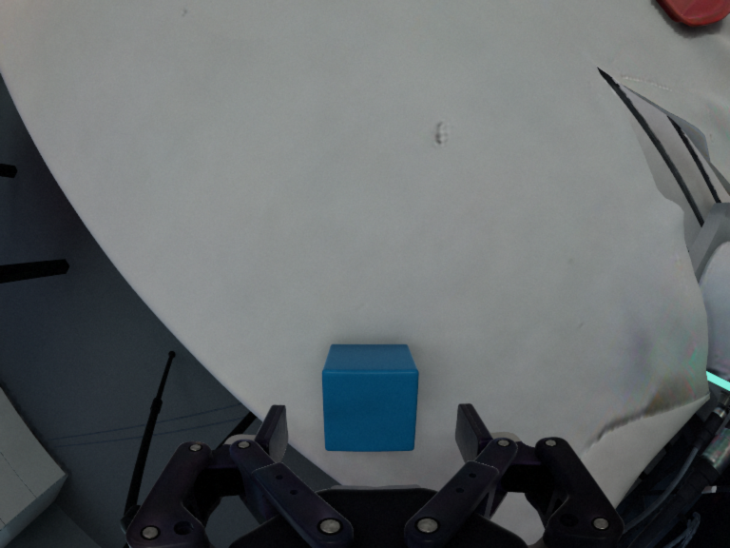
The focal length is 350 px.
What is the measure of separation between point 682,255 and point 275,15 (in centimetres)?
36.4

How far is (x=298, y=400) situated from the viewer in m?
0.226

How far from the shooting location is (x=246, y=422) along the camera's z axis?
0.660m

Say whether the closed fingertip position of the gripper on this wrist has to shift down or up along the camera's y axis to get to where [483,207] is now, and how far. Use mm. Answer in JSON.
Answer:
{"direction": "up", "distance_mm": 116}

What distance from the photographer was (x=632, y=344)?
0.680 feet

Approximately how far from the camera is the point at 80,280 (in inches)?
38.30

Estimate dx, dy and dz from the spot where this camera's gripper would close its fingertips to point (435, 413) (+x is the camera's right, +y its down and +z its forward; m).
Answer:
(0.045, 0.023, 0.051)

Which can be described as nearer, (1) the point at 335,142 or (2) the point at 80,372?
(1) the point at 335,142

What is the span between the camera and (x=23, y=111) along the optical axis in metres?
0.203

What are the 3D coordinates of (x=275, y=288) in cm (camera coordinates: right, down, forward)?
(-5.7, 0.9, 21.9)

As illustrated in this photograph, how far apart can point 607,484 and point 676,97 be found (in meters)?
0.352

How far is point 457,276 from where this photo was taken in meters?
0.218

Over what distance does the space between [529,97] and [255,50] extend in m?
0.195

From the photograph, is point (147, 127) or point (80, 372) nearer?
point (147, 127)

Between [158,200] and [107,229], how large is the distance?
5.3 centimetres

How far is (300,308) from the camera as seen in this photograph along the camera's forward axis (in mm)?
220

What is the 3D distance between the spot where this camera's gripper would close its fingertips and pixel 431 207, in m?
0.126

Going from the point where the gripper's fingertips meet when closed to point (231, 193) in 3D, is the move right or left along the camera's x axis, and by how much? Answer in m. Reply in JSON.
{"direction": "left", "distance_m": 0.090}

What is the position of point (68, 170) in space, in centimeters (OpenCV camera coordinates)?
(-24.6, -8.6, 21.0)

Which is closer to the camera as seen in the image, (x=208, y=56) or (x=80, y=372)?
(x=208, y=56)

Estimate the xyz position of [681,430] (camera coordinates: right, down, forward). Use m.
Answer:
(0.332, 0.164, 0.235)

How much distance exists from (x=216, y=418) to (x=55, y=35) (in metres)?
1.100

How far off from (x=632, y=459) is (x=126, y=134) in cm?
48.2

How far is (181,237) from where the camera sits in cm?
21.6

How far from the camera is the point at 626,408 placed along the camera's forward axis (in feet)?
0.689
